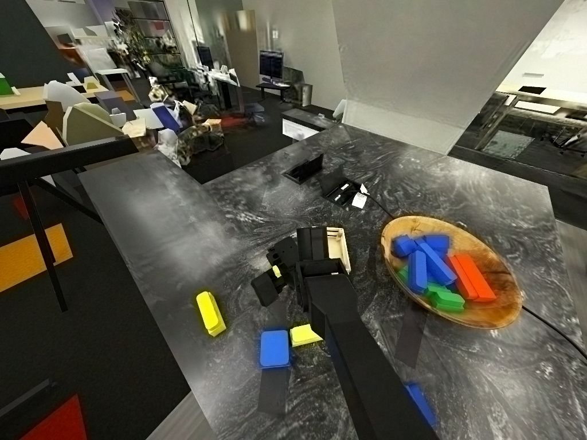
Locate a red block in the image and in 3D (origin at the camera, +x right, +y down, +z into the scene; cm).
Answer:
[468,286], at (47.9, 18.3, 47.5)

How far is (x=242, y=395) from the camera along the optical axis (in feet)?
1.197

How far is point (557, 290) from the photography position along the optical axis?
54.7 centimetres

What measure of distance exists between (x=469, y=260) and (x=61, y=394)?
2.165 meters

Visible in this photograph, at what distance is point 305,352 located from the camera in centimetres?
41.7

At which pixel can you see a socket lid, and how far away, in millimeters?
(304,173), 885 millimeters

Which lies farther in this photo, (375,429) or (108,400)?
(108,400)

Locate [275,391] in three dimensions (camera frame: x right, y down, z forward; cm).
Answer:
(-3.9, 36.6, 37.1)

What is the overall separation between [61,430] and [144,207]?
4.452 ft

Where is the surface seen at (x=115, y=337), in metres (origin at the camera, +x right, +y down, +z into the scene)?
(-1.249, 0.827, 1.216)

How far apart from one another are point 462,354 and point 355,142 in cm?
119.7

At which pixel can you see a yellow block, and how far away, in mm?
[212, 317], 409 mm

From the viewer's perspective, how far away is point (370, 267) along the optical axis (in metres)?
0.576

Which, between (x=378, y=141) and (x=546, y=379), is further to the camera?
(x=378, y=141)

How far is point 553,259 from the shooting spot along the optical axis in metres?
0.625

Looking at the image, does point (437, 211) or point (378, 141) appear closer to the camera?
point (437, 211)

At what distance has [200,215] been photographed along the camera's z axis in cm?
70.6

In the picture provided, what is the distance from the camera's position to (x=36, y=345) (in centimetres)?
117.2

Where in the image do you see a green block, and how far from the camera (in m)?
(456, 306), 0.465 m

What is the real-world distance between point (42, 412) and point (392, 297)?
1.957 m

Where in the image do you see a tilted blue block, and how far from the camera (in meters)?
(433,263), 0.520 meters

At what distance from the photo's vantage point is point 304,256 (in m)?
0.301
